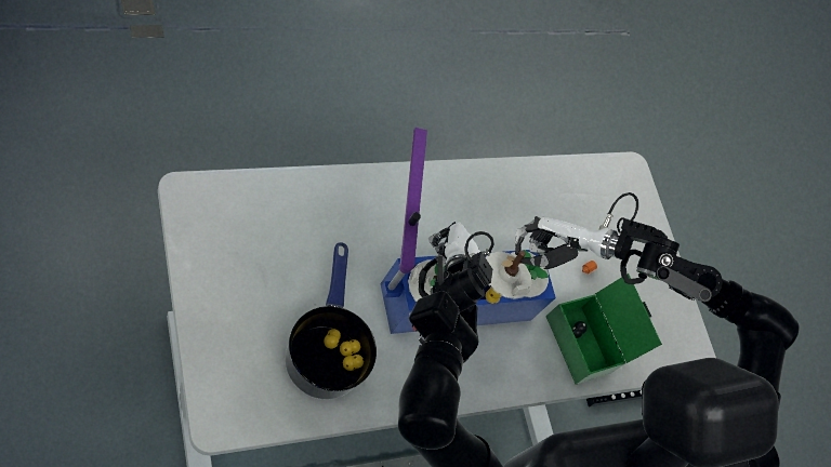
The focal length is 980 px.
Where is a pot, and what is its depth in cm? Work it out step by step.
Pixel: (307, 356)
Edges: (309, 310), (376, 344)
Apparent size = sqrt((376 - 309)**2 + (344 - 310)**2) = 75 px
Actual size ~ 14.7 cm
Depth = focal length * actual size / apparent size = 980 * 14.7 / 75 = 192.1 cm
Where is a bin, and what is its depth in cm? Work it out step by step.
Pixel: (598, 361)
Edges: (560, 349), (649, 310)
Apparent size = sqrt((649 - 560)**2 + (349 - 310)**2) = 97 px
Actual size ~ 20.9 cm
Depth = focal length * actual size / apparent size = 980 * 20.9 / 97 = 211.2 cm
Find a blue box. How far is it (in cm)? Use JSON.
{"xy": [404, 302], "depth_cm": 193.9}
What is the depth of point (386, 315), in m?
2.040
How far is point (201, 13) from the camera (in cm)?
314.9
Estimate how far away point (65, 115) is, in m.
2.842
